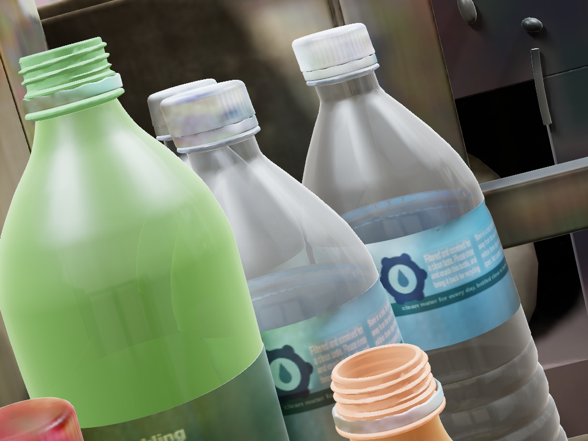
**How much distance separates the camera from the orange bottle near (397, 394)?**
about 30.2cm

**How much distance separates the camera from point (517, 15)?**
about 110.1cm

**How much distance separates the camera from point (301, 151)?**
about 50.2cm

